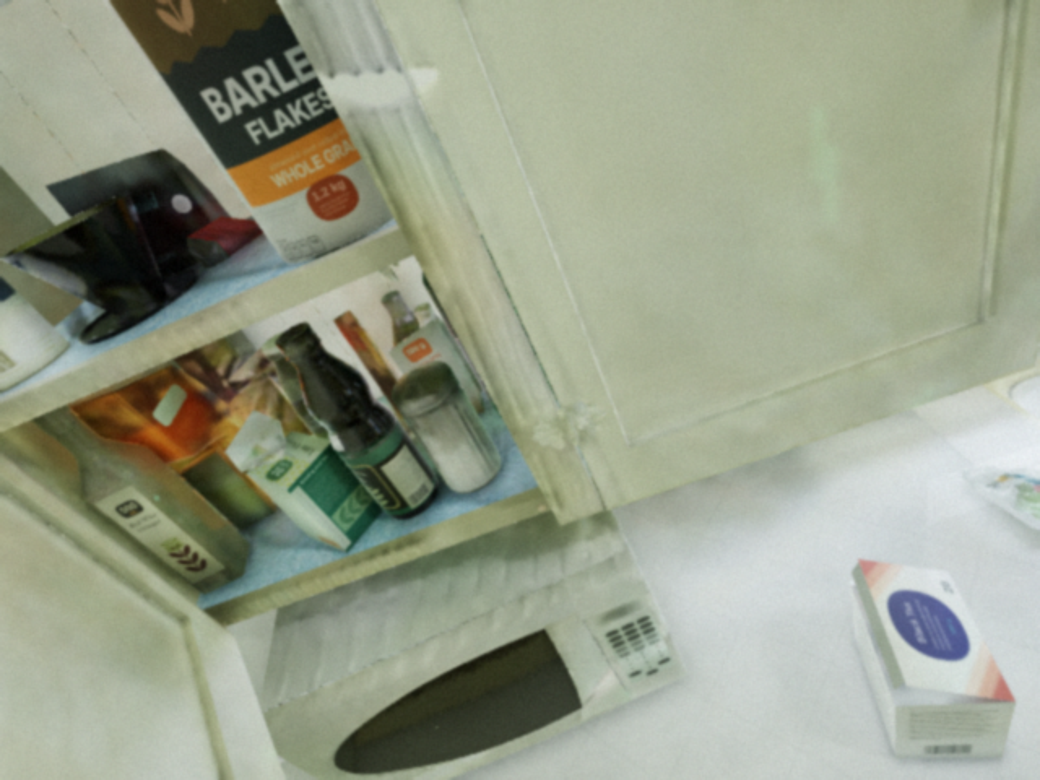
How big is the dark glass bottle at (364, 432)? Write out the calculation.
Actual span ≈ 23.4 cm
Endpoints: (290, 328), (422, 512)
Span in the image = √((422 − 290)² + (512 − 328)²) = 226 px
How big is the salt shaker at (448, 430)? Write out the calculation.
Actual span ≈ 15.0 cm
Endpoints: (412, 369), (483, 487)
Span in the image = √((483 − 412)² + (487 − 369)²) = 138 px
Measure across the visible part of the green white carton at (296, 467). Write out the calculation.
Actual span ≈ 17.4 cm
Endpoints: (247, 420), (363, 531)
Span in the image = √((363 − 247)² + (531 − 420)²) = 161 px
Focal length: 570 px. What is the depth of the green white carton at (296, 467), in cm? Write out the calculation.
Distance from the camera = focal length × actual span ÷ span in the image = 570 × 17.4 ÷ 161 = 61.6 cm
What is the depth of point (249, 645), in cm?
71.1
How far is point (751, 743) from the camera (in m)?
0.666
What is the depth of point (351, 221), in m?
0.424
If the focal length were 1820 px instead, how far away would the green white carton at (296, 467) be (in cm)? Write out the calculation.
Distance from the camera = focal length × actual span ÷ span in the image = 1820 × 17.4 ÷ 161 = 196.7 cm
